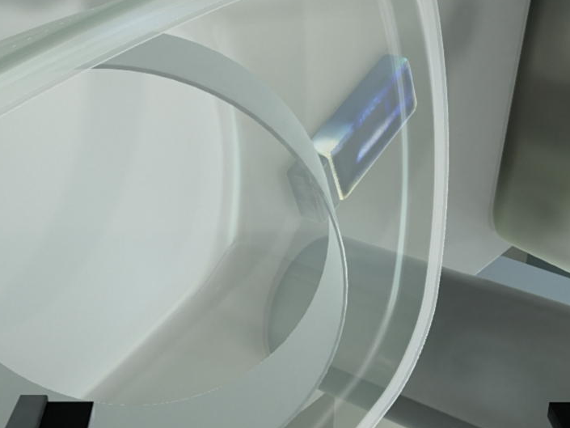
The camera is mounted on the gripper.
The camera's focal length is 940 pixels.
(1) Tell me which of the spot at [501, 185] and the spot at [316, 154] sits nearer to the lens.
Solution: It looks like the spot at [316, 154] is nearer.
(2) Quick check: how far is the spot at [501, 185] from the spot at [230, 419], in meters?
Solution: Estimated: 0.314 m.
(3) Which of the spot at [490, 300] and the spot at [286, 144] is the camera farther from?
Solution: The spot at [490, 300], I'd say.
(4) Which is nearer to the camera, would you say: the spot at [497, 424] or the spot at [230, 419]?
Solution: Closer: the spot at [230, 419]
(5) More than 0.7 m between the camera and the spot at [487, 294]?
Solution: Nope.
